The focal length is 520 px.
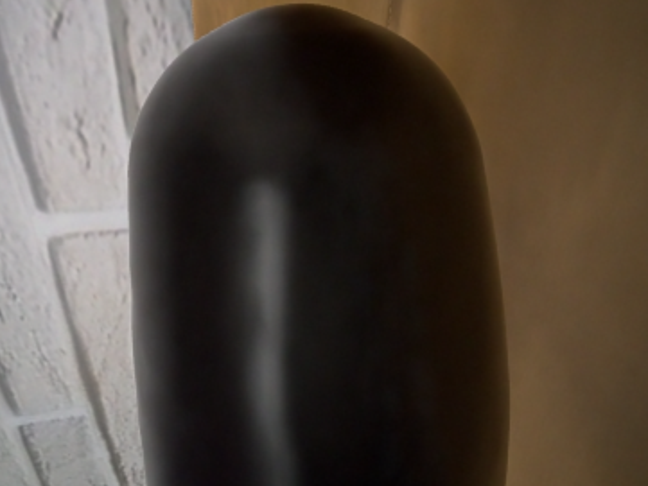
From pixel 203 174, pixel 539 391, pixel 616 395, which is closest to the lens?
pixel 203 174

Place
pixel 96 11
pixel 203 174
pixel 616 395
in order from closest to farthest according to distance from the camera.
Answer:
pixel 203 174, pixel 616 395, pixel 96 11

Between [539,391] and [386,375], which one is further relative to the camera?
[539,391]

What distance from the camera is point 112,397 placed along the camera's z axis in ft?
1.045

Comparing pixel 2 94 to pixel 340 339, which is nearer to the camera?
pixel 340 339

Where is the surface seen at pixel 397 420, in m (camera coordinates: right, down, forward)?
(0.006, 0.015, 0.043)

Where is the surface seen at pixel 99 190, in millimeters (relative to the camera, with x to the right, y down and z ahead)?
(-106, -25, 242)

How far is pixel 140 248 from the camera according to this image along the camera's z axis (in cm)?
4.7

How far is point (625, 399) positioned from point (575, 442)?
2.0 cm

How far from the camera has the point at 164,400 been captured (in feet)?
0.159

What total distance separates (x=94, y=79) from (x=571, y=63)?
0.616 ft

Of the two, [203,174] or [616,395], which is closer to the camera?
[203,174]

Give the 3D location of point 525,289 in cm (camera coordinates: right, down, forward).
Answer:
(4.6, 1.1, 11.9)

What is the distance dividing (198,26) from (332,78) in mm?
172

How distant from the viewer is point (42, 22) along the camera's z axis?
0.647 ft

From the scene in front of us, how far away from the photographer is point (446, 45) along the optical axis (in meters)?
0.153

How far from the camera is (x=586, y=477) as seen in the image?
10.3 centimetres

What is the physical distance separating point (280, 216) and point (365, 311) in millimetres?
10

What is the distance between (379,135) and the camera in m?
0.040

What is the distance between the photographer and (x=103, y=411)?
1.062ft

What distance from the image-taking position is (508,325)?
128 millimetres

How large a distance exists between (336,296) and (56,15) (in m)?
0.210

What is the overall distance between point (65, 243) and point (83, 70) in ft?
0.287
